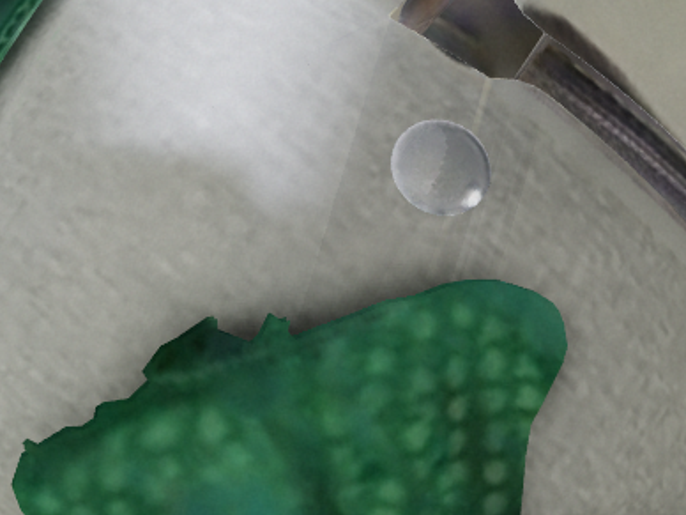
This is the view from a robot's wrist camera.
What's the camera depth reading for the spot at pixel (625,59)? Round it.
That's 0.09 m.
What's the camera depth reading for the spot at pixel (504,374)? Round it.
That's 0.11 m.
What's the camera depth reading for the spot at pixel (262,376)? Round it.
That's 0.10 m.
